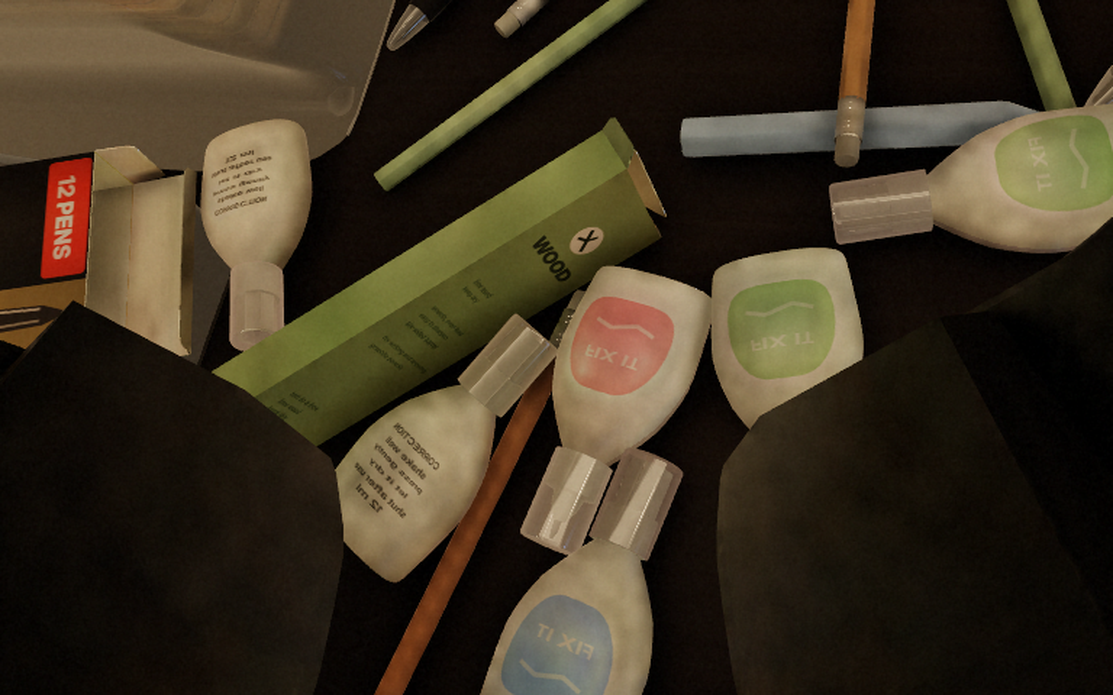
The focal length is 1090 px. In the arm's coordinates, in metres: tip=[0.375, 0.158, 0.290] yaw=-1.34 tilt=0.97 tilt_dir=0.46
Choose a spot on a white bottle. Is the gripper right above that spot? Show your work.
White bottle: at (419, 446)
Spot straight below the gripper: (789, 673)
Offset right in the picture ≈ -0.091 m
Offset up in the picture ≈ 0.059 m
Picture right, in the arm's axes = (cos(yaw), sin(yaw)) = (cos(-1.34), sin(-1.34)) = (0.229, -0.973)
Picture up, in the arm's axes = (-sin(yaw), cos(yaw)) = (0.973, 0.229)
Move = offset right · picture right + offset up · picture up = -0.091 · (0.229, -0.973) + 0.059 · (0.973, 0.229) = (0.037, 0.102) m
New position = tip + move = (0.375, 0.158) + (0.037, 0.102) = (0.412, 0.260) m
Distance to move = √(0.037² + 0.102²) = 0.109 m
Lined up (within 0.02 m)? 0.109 ≥ 0.02, so no
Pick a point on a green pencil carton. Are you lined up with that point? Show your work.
Green pencil carton: at (364, 364)
Spot straight below the gripper: (789, 673)
Offset right in the picture ≈ -0.106 m
Offset up in the picture ≈ 0.085 m
Picture right, in the arm's axes = (cos(yaw), sin(yaw)) = (cos(-1.34), sin(-1.34)) = (0.229, -0.973)
Picture up, in the arm's axes = (-sin(yaw), cos(yaw)) = (0.973, 0.229)
Move = offset right · picture right + offset up · picture up = -0.106 · (0.229, -0.973) + 0.085 · (0.973, 0.229) = (0.058, 0.123) m
New position = tip + move = (0.375, 0.158) + (0.058, 0.123) = (0.433, 0.281) m
Distance to move = √(0.058² + 0.123²) = 0.136 m
Lined up (within 0.02 m)? 0.136 ≥ 0.02, so no
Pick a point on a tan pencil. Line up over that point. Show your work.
Tan pencil: at (515, 13)
Spot straight below the gripper: (789, 673)
Offset right in the picture ≈ -0.071 m
Offset up in the picture ≈ 0.213 m
Picture right, in the arm's axes = (cos(yaw), sin(yaw)) = (cos(-1.34), sin(-1.34)) = (0.229, -0.973)
Picture up, in the arm's axes = (-sin(yaw), cos(yaw)) = (0.973, 0.229)
Move = offset right · picture right + offset up · picture up = -0.071 · (0.229, -0.973) + 0.213 · (0.973, 0.229) = (0.191, 0.118) m
New position = tip + move = (0.375, 0.158) + (0.191, 0.118) = (0.566, 0.276) m
Distance to move = √(0.191² + 0.118²) = 0.225 m
Already lined up (within 0.02 m)? 0.225 ≥ 0.02, so no
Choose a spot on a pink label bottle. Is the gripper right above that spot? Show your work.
Pink label bottle: at (629, 367)
Spot straight below the gripper: (789, 673)
Offset right in the picture ≈ -0.032 m
Offset up in the picture ≈ 0.076 m
Picture right, in the arm's axes = (cos(yaw), sin(yaw)) = (cos(-1.34), sin(-1.34)) = (0.229, -0.973)
Picture up, in the arm's axes = (-sin(yaw), cos(yaw)) = (0.973, 0.229)
Move = offset right · picture right + offset up · picture up = -0.032 · (0.229, -0.973) + 0.076 · (0.973, 0.229) = (0.067, 0.049) m
New position = tip + move = (0.375, 0.158) + (0.067, 0.049) = (0.442, 0.207) m
Distance to move = √(0.067² + 0.049²) = 0.083 m
Lined up (within 0.02 m)? 0.083 ≥ 0.02, so no
